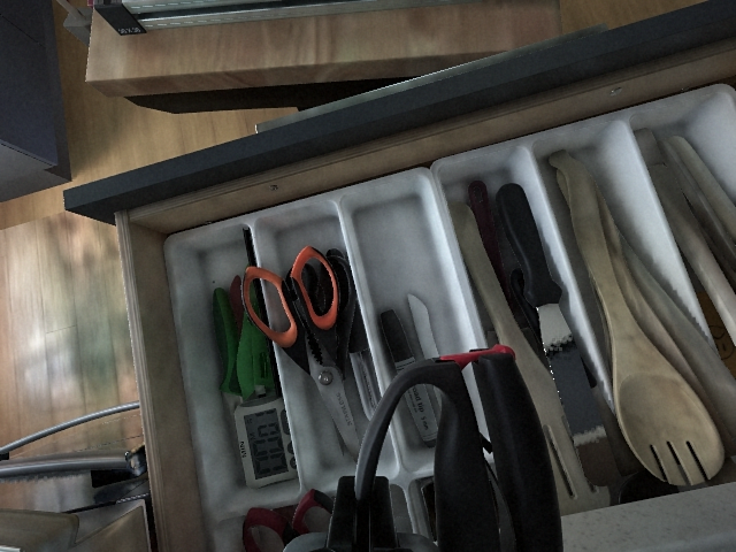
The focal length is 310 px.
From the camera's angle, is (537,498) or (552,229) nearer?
(537,498)

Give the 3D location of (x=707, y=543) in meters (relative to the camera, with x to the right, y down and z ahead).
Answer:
(0.172, 0.135, 0.155)

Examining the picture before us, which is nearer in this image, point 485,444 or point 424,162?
point 485,444

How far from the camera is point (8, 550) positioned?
0.636 feet

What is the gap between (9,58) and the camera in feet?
3.538

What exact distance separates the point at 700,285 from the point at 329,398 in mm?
374

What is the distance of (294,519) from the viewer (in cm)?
26.5

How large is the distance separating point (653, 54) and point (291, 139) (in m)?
0.305

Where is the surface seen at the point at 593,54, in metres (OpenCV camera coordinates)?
(0.175, -0.171, 0.237)

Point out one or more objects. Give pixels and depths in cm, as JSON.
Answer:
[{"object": "wooden utensil", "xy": [659, 415], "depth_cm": 24.7}, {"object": "wooden spoon", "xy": [690, 347], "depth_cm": 26.1}, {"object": "open drawer", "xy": [404, 120], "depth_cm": 25.5}]

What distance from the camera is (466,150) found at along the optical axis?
30.9 centimetres

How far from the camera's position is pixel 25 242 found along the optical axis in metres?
1.253

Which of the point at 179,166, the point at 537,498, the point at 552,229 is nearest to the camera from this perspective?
the point at 537,498

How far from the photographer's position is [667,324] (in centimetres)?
26.9

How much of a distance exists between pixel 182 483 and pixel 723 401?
459mm

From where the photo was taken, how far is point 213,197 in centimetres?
28.1

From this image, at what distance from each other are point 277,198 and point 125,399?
1.265 m

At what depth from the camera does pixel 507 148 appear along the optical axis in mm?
300
